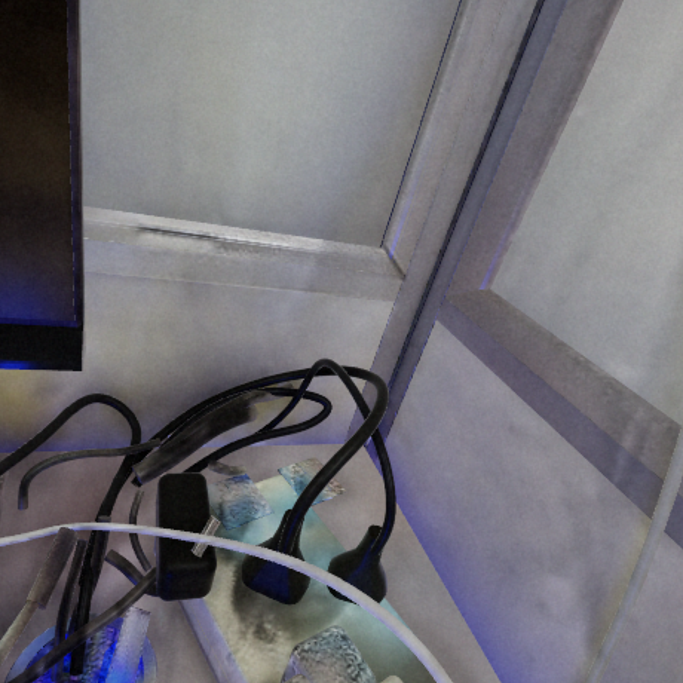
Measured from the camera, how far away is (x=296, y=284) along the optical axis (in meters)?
0.31

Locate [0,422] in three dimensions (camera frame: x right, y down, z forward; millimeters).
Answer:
(-214, 51, 287)

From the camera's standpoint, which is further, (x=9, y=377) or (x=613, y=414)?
(x=9, y=377)

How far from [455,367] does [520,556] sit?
0.12 m

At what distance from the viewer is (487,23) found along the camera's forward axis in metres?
0.28

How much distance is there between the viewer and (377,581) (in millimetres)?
242

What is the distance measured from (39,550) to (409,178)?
0.999ft

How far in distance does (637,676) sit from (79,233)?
0.28 metres

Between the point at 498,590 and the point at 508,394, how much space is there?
0.11m

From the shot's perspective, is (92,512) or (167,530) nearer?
(167,530)

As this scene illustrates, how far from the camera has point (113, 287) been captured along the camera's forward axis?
271 millimetres

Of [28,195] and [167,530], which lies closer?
[28,195]

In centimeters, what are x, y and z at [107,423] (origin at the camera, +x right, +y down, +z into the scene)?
(-15.8, 5.6, 31.6)

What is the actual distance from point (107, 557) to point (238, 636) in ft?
0.26

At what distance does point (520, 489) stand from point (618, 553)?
0.06m

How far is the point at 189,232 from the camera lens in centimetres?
27.4

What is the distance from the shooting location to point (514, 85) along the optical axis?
29.1 cm

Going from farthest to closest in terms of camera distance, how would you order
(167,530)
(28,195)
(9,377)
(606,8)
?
(9,377) > (606,8) > (167,530) > (28,195)

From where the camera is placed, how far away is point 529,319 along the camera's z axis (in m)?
0.29

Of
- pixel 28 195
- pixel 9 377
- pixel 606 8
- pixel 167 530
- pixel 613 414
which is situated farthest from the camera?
pixel 9 377

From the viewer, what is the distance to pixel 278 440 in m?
0.38

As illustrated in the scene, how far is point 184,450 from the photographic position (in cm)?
26.7

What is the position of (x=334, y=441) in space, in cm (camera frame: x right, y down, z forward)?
(-0.7, 8.3, 40.3)
